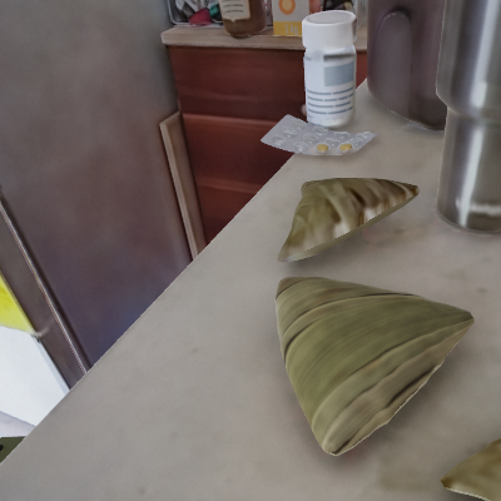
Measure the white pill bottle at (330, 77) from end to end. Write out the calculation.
Actual size: about 7.7 cm
Edges: (329, 50), (333, 127)
Apparent size = sqrt((333 - 329)^2 + (127 - 50)^2) = 77 px
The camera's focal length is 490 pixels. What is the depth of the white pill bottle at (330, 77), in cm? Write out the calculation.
Depth = focal length * actual size / apparent size = 490 * 7.7 / 77 = 49.0 cm
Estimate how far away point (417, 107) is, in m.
0.505
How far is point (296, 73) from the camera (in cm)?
90.2
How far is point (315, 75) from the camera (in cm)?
50.3
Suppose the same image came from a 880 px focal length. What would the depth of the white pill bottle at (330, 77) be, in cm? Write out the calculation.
Depth = focal length * actual size / apparent size = 880 * 7.7 / 77 = 88.0 cm
